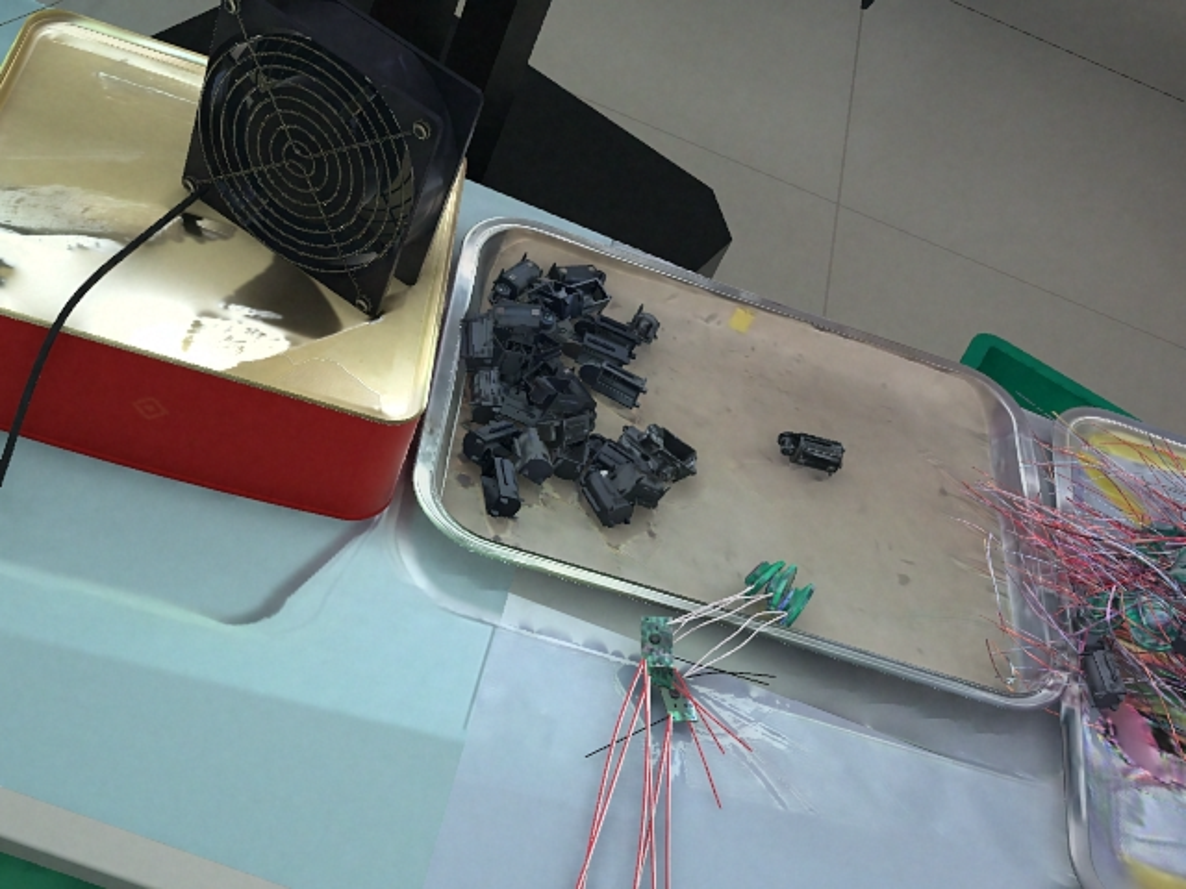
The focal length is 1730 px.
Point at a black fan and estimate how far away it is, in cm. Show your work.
Location: (367, 147)
Edge pixels: (207, 60), (442, 214)
Span in the image = sqrt((442 - 207)^2 + (214 - 60)^2) = 281 px
Actual span ≈ 12.7 cm
Distance = focal length * actual span / span in the image = 1730 * 12.7 / 281 = 78.2 cm
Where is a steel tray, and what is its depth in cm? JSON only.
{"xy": [428, 475], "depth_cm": 82.6}
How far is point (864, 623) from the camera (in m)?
0.887
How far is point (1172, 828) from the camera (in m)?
0.852
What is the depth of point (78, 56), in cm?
88.5
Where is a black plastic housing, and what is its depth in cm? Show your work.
Location: (818, 447)
Edge pixels: (780, 445), (841, 460)
Span in the image = sqrt((841 - 780)^2 + (460 - 445)^2) = 63 px
Actual span ≈ 3.5 cm
Distance = focal length * actual span / span in the image = 1730 * 3.5 / 63 = 96.1 cm
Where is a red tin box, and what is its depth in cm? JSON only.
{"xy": [264, 465], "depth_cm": 79.1}
